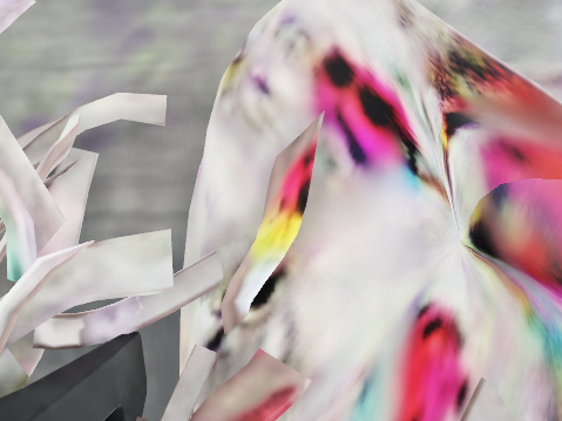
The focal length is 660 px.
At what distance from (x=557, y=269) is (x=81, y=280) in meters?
0.08

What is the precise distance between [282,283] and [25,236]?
0.155 ft

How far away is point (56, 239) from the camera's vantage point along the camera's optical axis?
141 millimetres

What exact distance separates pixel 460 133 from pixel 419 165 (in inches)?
0.67

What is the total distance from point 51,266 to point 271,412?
47 millimetres

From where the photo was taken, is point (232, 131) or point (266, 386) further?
point (232, 131)

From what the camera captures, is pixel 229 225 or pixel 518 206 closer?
pixel 518 206

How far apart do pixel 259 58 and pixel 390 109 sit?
0.092ft

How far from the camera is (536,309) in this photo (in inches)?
4.03

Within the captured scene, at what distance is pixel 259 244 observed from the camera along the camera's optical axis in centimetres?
11.6

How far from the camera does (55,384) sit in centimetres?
9.7

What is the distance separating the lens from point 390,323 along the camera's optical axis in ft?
0.39

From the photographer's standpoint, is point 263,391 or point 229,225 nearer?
point 263,391

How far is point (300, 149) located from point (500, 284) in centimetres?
4.3

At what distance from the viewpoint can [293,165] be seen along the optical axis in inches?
4.75

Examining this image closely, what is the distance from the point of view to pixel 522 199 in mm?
105

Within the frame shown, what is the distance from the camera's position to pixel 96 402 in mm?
104

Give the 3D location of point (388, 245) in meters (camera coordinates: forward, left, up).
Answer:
(0.122, -0.020, -0.007)

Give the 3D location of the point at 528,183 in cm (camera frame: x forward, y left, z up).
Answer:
(10.6, -4.1, 0.4)

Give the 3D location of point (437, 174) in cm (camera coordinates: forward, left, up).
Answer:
(12.2, -2.9, 0.7)

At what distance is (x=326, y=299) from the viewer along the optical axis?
0.12m
